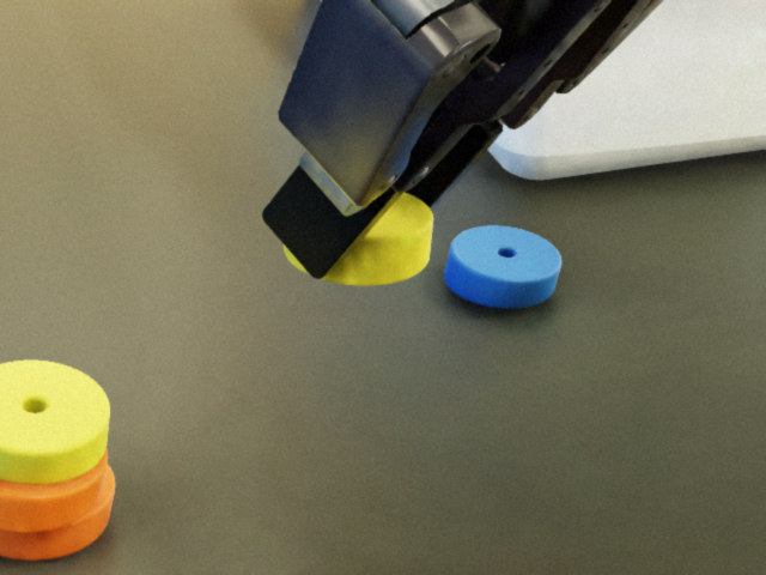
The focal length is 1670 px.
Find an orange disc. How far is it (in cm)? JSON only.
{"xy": [34, 518], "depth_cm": 39.3}
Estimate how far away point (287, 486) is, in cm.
44.2
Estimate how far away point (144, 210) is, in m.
0.573
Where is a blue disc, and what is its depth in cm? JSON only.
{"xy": [504, 254], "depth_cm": 54.5}
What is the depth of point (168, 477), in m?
0.441
